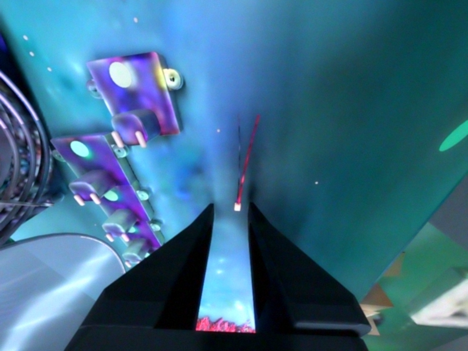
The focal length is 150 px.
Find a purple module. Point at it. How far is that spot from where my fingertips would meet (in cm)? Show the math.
Where the fingertips would meet: pixel (231, 209), depth ~ 11.6 cm
Purple module: pixel (152, 109), depth ~ 7.8 cm
Forward = object depth - fingertip depth = 7.8 - 11.6 = -3.8 cm
Right of the fingertips ~ -4.0 cm
Down from the fingertips ~ -6.0 cm
Distance = sqrt(forward**2 + right**2 + down**2) = sqrt((-3.8)**2 + (-4.0)**2 + (-6.0)**2) = 8.2 cm
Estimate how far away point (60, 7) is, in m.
0.065
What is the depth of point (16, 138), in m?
0.091
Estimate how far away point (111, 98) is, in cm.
7.6
